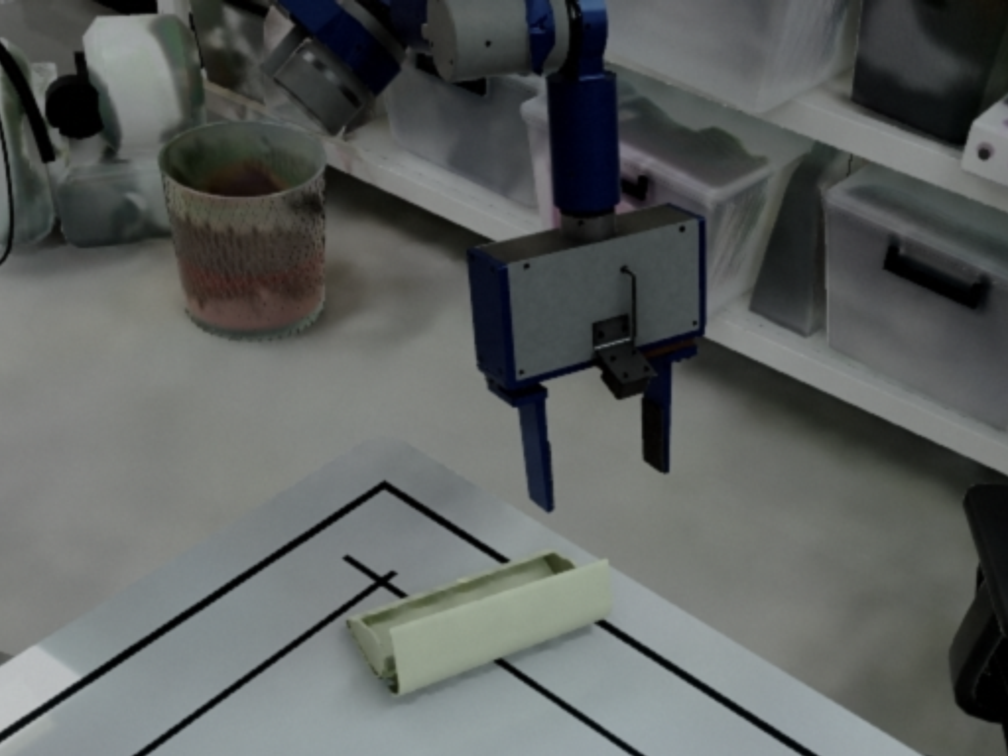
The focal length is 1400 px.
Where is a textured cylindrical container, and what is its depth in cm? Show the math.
Location: (217, 209)
Opposite edges: (242, 120), (242, 340)
Size in pixels = 340 - 120 = 220 px
Physical size ≈ 40.2 cm
Depth = focal length × physical size / size in pixels = 1400 × 40.2 / 220 = 255.8 cm
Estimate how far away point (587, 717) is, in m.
0.94
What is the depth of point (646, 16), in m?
2.07
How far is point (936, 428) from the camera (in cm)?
224.2
